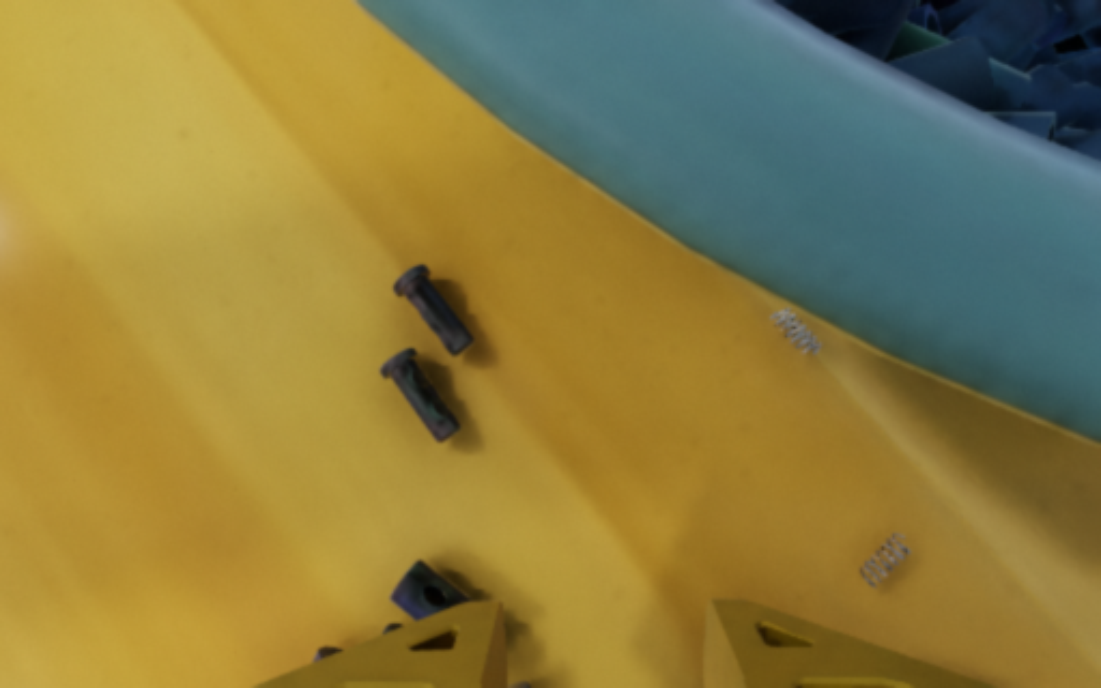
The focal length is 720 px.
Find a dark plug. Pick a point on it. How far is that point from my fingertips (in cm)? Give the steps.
Where the fingertips would meet: at (604, 625), depth ~ 9.0 cm
Dark plug: at (444, 327), depth ~ 12.6 cm
Forward = object depth - fingertip depth = 12.6 - 9.0 = 3.6 cm
Right of the fingertips ~ -2.5 cm
Down from the fingertips ~ -3.8 cm
Straight-line distance = sqrt(forward**2 + right**2 + down**2) = sqrt(3.6**2 + (-2.5)**2 + (-3.8)**2) = 5.8 cm
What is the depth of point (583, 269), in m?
0.134
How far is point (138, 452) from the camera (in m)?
0.128
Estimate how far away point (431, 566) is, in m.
0.125
